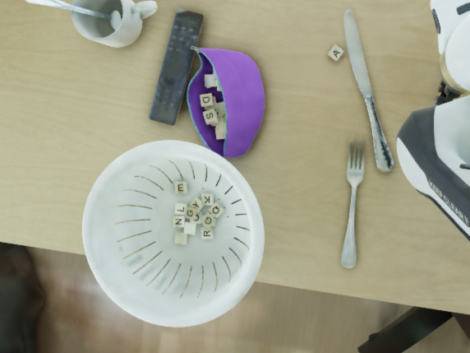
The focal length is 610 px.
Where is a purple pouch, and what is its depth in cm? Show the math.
Position in the image: (241, 79)
Opposite edges: (186, 99), (264, 107)
Span in pixels = √((264 - 186)² + (107 - 99)²) = 78 px
Real span ≈ 12.3 cm
Distance from the camera = focal length · real span / span in pixels = 610 · 12.3 / 78 = 96.2 cm
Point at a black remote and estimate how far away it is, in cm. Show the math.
Position in the image: (179, 39)
Opposite edges: (161, 122), (190, 11)
Span in pixels = √((190 - 161)² + (122 - 11)²) = 115 px
Real span ≈ 17.8 cm
Distance from the camera = focal length · real span / span in pixels = 610 · 17.8 / 115 = 94.4 cm
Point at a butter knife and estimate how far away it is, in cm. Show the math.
Position in the image: (361, 75)
Opposite edges: (346, 10), (387, 171)
Span in pixels = √((387 - 346)² + (171 - 10)²) = 166 px
Real span ≈ 25.5 cm
Distance from the camera = focal length · real span / span in pixels = 610 · 25.5 / 166 = 93.7 cm
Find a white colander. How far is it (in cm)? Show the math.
Position in the image: (159, 304)
Opposite edges: (107, 167), (240, 300)
Span in pixels = √((240 - 107)² + (300 - 167)²) = 188 px
Real span ≈ 26.3 cm
Distance from the camera = focal length · real span / span in pixels = 610 · 26.3 / 188 = 85.3 cm
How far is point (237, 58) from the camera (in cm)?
94.1
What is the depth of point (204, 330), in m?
1.849
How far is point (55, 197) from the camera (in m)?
1.044
